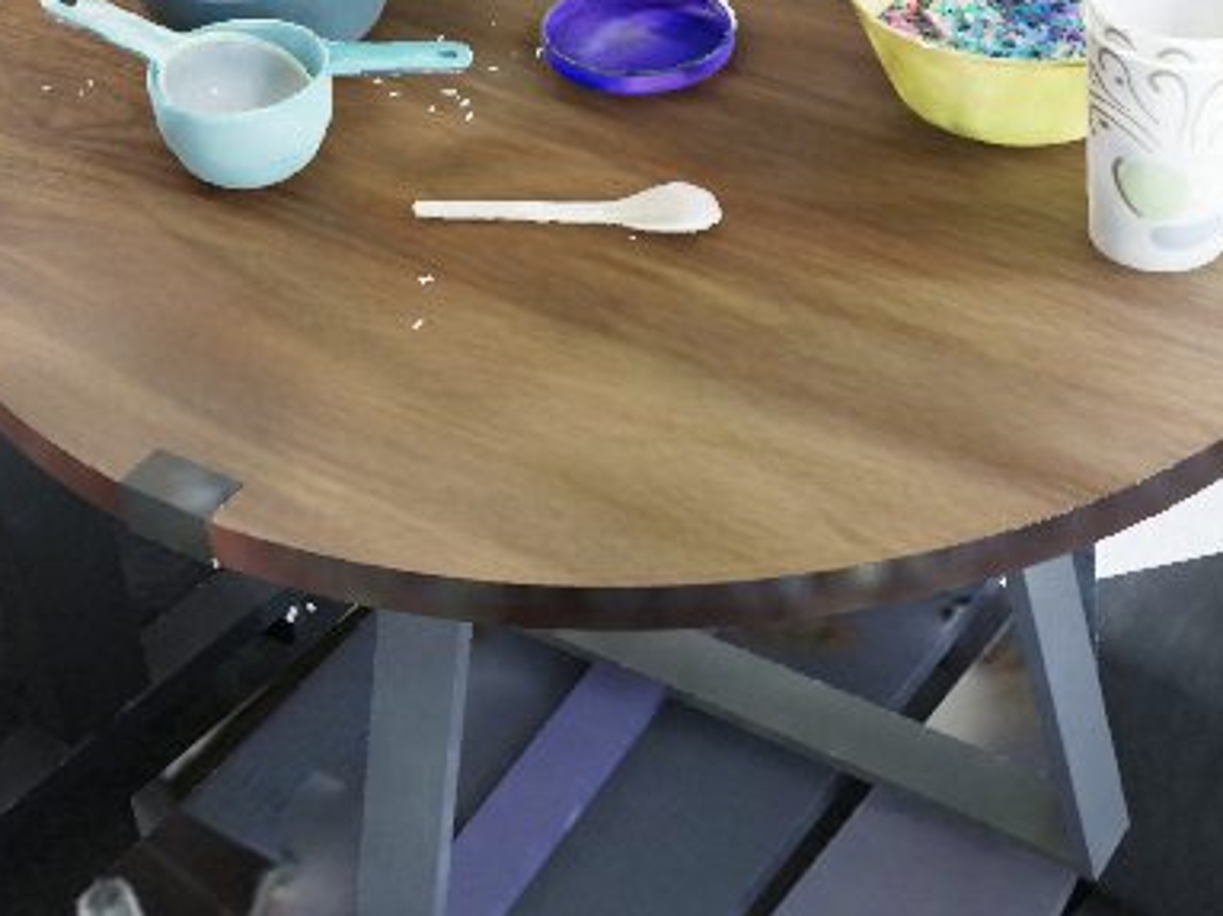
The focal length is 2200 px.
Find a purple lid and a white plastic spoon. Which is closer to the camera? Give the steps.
Purple lid: pixel (598, 46), depth ~ 117.0 cm
White plastic spoon: pixel (646, 209), depth ~ 105.5 cm
Depths: 105.5 < 117.0
Closer to the camera: white plastic spoon
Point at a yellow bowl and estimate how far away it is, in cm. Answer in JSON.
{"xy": [1026, 116], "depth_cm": 103.3}
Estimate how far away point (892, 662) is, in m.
1.406
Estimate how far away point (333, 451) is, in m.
0.946
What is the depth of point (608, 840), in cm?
132.1
